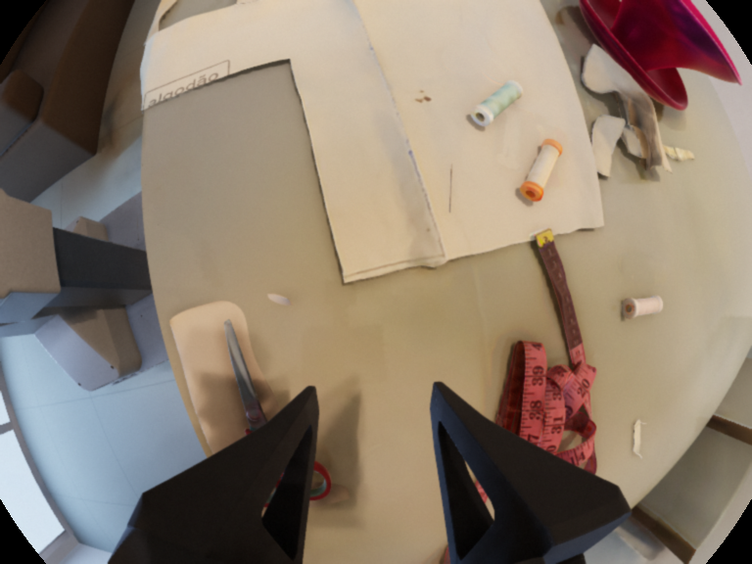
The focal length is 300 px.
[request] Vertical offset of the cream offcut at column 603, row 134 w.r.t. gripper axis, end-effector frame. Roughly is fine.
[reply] Moving 5 inches up aligns it.
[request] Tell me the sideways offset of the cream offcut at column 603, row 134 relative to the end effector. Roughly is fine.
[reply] Should be 9 inches right.
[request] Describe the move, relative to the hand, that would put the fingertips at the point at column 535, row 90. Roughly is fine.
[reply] Go 6 inches right, 7 inches up and 7 inches forward.
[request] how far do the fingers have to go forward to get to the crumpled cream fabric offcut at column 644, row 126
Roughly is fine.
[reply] 7 inches along the approach axis.
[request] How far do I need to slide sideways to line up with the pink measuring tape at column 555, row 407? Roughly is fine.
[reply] 5 inches right, more or less.
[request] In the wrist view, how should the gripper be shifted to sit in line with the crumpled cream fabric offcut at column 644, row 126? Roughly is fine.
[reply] 12 inches right and 7 inches up.
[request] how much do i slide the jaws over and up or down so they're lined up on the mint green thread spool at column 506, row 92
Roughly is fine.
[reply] 4 inches right and 6 inches up, then it's aligned.
